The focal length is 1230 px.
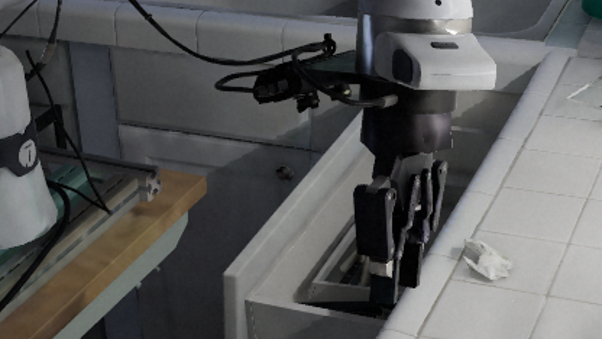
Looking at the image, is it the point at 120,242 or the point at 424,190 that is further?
the point at 120,242

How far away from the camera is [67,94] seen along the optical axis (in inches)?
89.05

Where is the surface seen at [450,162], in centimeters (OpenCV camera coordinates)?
(23.4, -1.0, 193.1)

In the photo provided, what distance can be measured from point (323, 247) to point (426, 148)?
2.545ft

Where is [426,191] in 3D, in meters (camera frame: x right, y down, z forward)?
(0.100, 0.018, 0.988)

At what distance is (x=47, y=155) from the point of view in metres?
1.79

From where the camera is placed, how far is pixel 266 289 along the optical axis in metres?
1.54

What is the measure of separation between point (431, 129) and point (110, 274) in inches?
29.73

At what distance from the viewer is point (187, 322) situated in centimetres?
239.5

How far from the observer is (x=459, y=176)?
6.302 ft

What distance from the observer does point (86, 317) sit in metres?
1.58

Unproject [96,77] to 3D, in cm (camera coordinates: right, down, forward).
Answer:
(-37.1, -16.7, 223.2)

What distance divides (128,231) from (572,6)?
87.1cm

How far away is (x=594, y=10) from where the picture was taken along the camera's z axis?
6.539ft

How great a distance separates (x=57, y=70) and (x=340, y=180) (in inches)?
28.04

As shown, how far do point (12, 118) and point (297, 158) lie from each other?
737 millimetres

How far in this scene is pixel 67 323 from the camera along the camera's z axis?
1518 mm

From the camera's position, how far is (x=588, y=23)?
1.99 m

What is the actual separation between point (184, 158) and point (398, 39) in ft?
4.43
